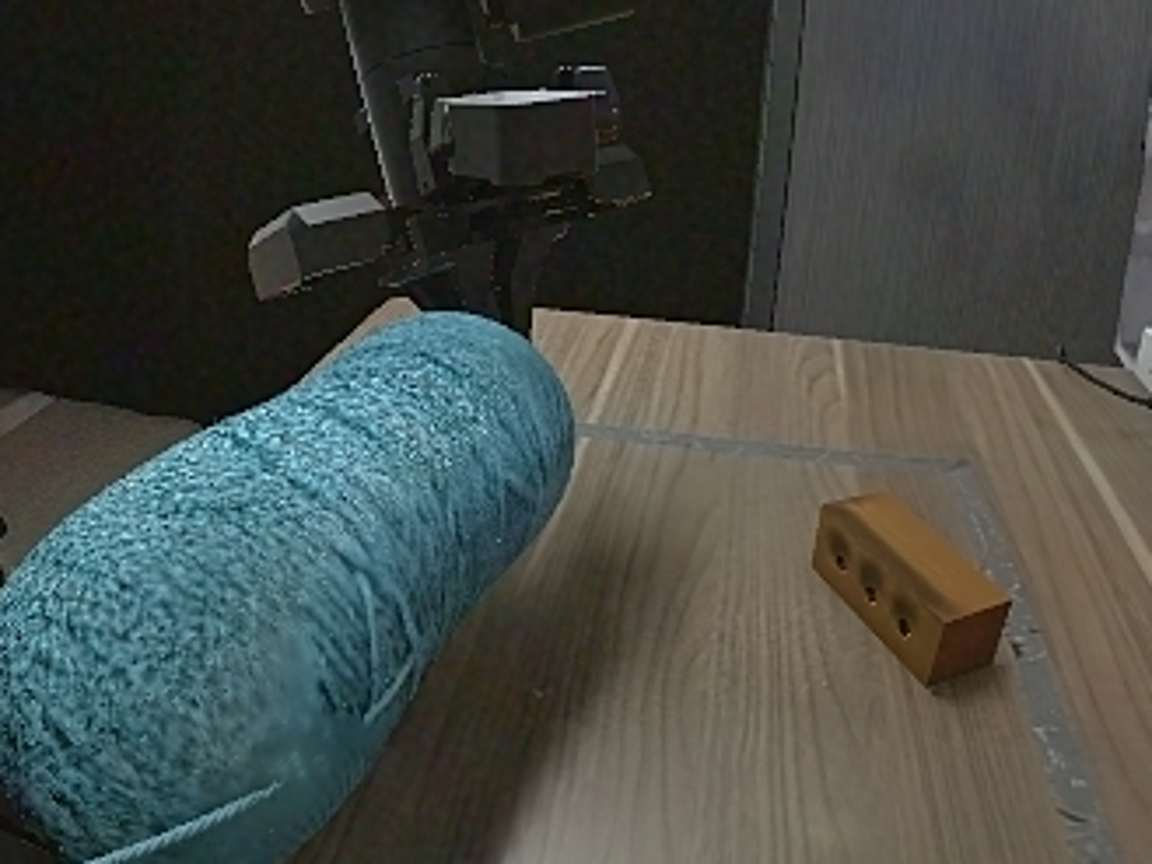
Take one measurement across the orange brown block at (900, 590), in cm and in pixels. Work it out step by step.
Physical span ≈ 5.5 cm
Opposite edges: (866, 625), (948, 544)
Span in pixels = √((948 − 866)² + (625 − 544)²) = 115 px
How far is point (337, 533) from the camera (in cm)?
24.1
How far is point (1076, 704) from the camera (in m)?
0.377
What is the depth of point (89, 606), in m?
0.186
